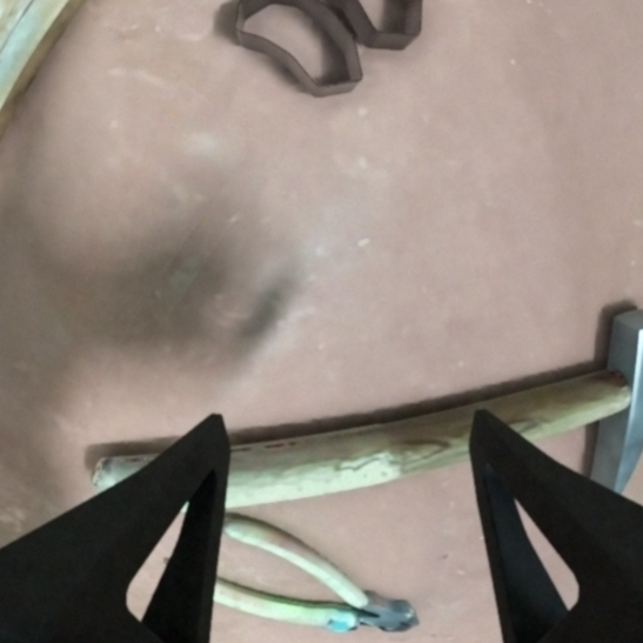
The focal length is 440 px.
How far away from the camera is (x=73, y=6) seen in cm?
13.5

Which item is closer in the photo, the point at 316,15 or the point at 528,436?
the point at 316,15

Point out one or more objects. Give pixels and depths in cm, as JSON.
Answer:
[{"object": "pliers", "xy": [361, 604], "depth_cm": 24.6}, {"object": "hammer", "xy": [630, 379], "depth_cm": 19.6}]

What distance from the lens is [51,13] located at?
0.129 meters

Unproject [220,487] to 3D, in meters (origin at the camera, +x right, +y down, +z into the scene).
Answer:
(-0.026, 0.042, 0.105)

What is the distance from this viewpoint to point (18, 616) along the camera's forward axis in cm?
3.8

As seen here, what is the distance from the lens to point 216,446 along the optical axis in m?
0.105

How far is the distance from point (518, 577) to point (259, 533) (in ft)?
0.551

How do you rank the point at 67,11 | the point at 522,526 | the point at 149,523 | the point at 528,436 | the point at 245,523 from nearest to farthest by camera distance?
1. the point at 149,523
2. the point at 522,526
3. the point at 67,11
4. the point at 528,436
5. the point at 245,523

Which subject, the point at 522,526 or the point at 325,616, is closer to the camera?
the point at 522,526

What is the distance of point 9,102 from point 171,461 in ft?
0.567

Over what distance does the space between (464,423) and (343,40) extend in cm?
17.5

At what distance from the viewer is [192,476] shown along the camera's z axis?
3.47 inches

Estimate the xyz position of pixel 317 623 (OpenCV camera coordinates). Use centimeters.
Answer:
(-0.8, 20.0, 24.6)

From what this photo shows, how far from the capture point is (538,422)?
193 millimetres

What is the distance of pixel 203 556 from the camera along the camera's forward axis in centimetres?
9.2

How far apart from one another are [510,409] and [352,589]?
0.152 metres

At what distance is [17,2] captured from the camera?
125 millimetres
